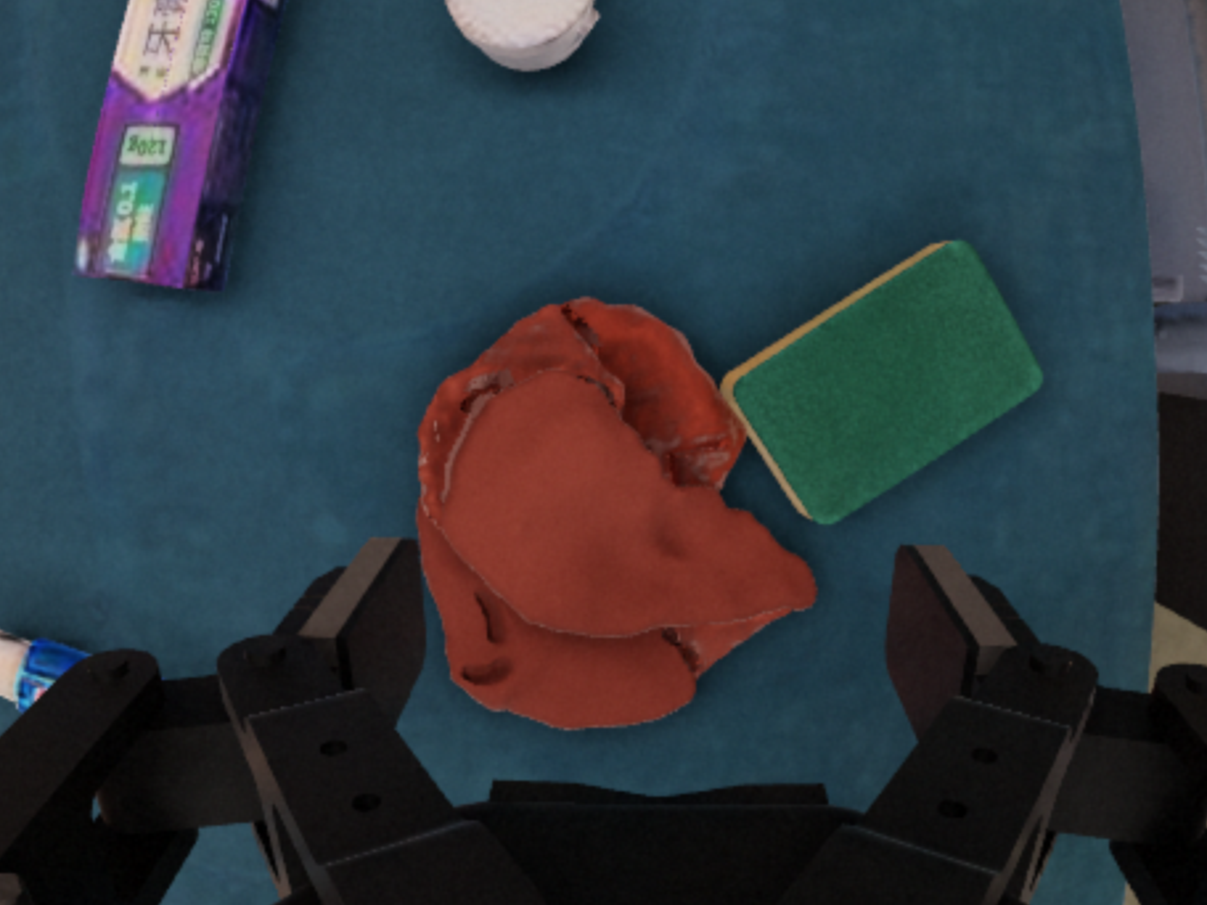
Looking through the camera, the sponge is about 356mm away.
A grasp on the sponge requires a jaw opening of about 70mm.
The reddish-brown cloth has a width of 136mm.
